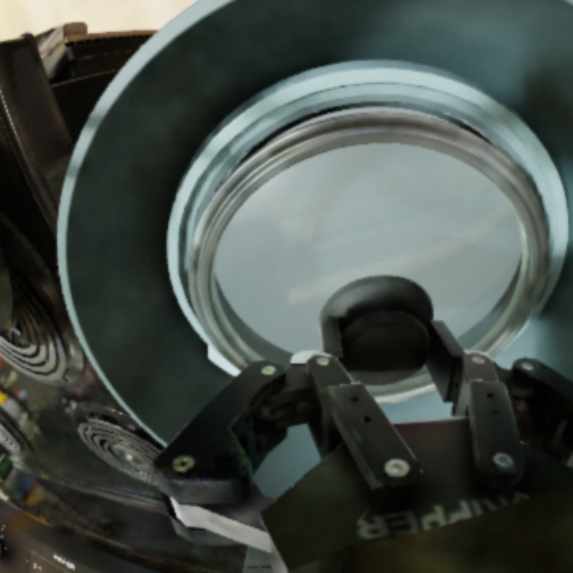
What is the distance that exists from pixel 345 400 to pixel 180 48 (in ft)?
0.350

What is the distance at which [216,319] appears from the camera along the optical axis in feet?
0.649

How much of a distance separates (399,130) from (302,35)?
0.165ft

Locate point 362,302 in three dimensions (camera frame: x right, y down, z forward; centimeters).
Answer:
(3.3, 0.7, 16.1)

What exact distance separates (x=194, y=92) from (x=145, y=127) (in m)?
0.021

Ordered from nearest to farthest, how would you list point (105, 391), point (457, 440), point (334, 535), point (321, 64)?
point (334, 535)
point (457, 440)
point (321, 64)
point (105, 391)

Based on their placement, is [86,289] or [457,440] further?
[86,289]

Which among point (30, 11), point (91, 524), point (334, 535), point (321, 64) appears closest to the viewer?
point (334, 535)

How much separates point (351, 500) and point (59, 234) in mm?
133

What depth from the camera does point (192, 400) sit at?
22.9cm

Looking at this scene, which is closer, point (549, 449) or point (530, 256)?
point (549, 449)

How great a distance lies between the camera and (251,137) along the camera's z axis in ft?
0.482

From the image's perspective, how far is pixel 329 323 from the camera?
162 mm

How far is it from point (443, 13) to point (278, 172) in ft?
0.276

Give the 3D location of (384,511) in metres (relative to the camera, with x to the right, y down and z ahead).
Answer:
(0.019, 0.047, 0.067)

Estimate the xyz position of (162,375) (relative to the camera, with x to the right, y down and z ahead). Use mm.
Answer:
(-75, 52, 215)

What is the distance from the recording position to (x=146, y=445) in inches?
14.35

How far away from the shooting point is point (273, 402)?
118 millimetres

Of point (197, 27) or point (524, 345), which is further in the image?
point (524, 345)

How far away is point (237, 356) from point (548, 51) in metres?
0.207

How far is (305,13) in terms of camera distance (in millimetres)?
93

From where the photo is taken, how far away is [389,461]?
73 millimetres

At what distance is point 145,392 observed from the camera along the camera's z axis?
203 millimetres
